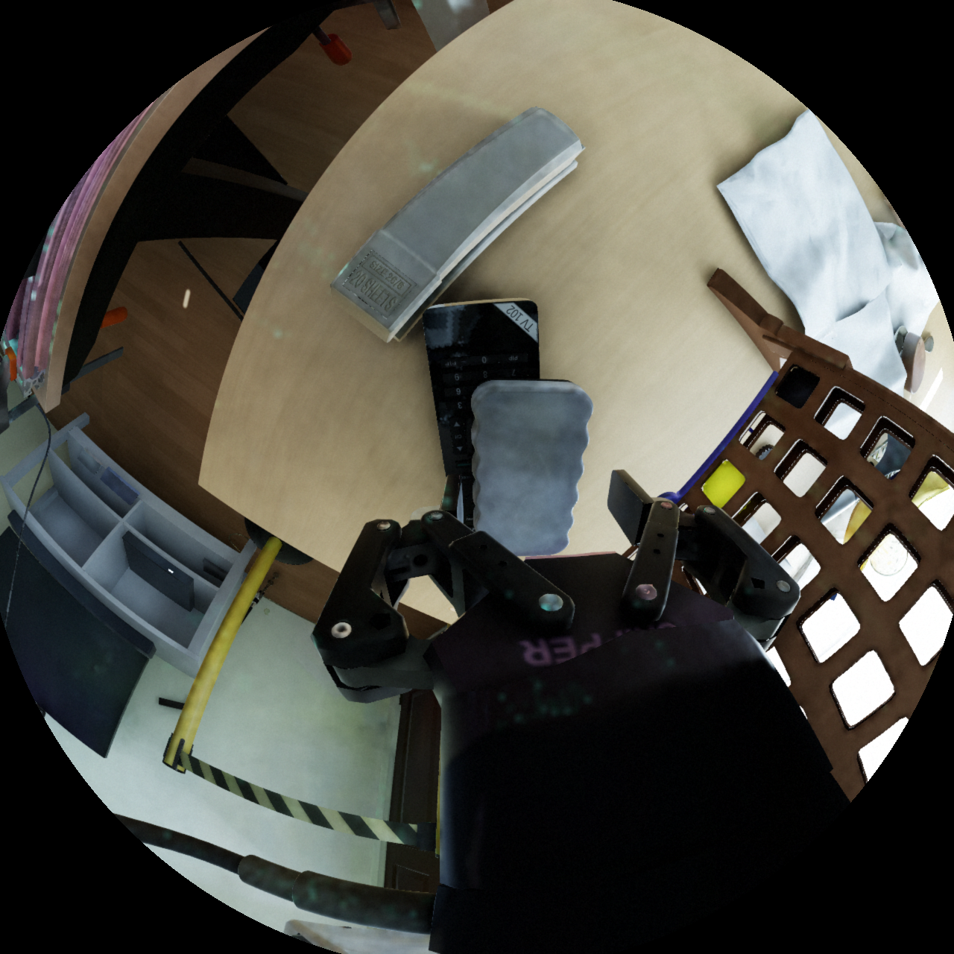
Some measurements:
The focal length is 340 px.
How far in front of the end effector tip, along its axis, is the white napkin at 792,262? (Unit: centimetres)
1.4
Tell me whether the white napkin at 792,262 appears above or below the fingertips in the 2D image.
above
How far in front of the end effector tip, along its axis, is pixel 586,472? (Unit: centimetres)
4.8
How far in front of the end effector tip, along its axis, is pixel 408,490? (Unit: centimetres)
5.0
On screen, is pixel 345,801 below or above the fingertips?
below
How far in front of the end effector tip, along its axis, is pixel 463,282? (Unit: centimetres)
2.9
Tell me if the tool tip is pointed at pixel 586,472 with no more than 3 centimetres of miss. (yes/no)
no
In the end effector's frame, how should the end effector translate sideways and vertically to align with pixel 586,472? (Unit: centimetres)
4.4 right, then 1.6 down
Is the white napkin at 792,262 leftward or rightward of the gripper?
right
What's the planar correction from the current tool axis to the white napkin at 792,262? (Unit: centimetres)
17.9 right, then 15.2 up
